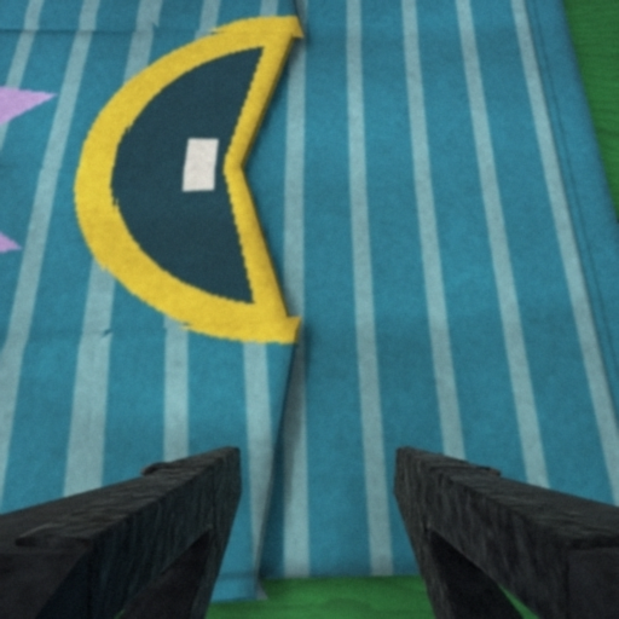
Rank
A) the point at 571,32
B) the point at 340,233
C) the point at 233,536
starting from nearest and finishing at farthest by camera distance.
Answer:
1. the point at 233,536
2. the point at 340,233
3. the point at 571,32

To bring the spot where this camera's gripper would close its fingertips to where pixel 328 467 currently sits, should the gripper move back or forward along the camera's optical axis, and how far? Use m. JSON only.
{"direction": "forward", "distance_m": 0.039}

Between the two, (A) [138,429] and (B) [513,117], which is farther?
(B) [513,117]

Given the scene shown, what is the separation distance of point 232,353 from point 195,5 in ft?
0.543

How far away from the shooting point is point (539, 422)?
0.167 meters

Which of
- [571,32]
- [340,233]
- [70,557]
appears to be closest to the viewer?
[70,557]

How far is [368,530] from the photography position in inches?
6.14

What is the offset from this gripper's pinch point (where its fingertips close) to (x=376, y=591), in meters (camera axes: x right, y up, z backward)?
(0.018, -0.050, -0.030)

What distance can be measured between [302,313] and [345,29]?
0.142m

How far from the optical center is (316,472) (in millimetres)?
162

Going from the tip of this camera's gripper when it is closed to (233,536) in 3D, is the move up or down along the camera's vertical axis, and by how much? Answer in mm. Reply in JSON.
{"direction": "down", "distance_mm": 30}

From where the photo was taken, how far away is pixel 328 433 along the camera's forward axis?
0.167 metres

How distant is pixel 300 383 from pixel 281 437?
0.020m

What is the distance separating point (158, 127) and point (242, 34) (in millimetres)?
60

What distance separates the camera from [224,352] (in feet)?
0.554

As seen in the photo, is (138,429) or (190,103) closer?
(138,429)

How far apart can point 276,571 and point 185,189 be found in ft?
0.457

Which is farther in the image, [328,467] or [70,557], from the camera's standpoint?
[328,467]

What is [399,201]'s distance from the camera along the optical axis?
0.199 m

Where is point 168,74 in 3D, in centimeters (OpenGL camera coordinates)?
(-6.1, 10.1, -21.8)

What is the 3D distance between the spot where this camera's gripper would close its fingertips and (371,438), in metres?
0.046

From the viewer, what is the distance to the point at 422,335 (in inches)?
7.04

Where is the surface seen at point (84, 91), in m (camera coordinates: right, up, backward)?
(-0.096, 0.093, -0.215)

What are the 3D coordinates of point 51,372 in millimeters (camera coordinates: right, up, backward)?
(-85, -21, -167)

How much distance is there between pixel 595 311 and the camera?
18.2cm

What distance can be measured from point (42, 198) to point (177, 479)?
154mm

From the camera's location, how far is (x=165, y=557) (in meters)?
0.074
